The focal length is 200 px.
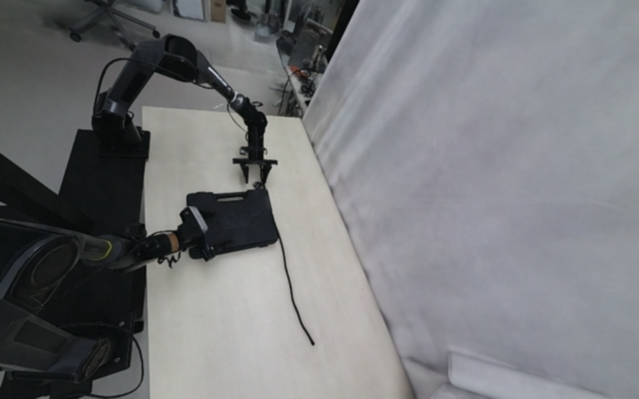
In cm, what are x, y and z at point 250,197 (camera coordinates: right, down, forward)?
(-25.6, -0.8, 72.5)

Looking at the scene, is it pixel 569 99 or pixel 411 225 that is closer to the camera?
pixel 569 99

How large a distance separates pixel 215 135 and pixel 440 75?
84.4 centimetres

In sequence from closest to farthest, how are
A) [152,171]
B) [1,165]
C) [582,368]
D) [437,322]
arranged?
[1,165] < [582,368] < [437,322] < [152,171]

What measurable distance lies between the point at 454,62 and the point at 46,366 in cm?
92.3

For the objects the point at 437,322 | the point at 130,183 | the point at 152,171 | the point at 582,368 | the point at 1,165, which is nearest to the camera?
the point at 1,165

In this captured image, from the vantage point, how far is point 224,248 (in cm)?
61.2

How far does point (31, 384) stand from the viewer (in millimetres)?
397

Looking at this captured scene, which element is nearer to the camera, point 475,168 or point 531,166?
point 531,166

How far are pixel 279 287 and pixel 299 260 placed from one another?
0.115 meters

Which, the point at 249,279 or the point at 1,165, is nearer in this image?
the point at 1,165

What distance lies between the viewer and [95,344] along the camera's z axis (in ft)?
1.114

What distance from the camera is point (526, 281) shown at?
398mm

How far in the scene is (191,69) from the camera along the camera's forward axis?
0.481 m

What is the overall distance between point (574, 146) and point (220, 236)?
818mm

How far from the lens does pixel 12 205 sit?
373 millimetres

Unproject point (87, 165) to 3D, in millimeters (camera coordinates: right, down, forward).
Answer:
(-717, -104, 610)

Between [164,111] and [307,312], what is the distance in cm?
97.4

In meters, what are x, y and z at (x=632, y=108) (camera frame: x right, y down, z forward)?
(0.444, -0.129, 0.280)

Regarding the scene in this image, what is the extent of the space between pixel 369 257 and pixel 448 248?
321 millimetres

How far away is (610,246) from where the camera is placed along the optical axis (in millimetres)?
308

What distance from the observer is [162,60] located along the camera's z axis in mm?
454

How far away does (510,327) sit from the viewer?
0.429m
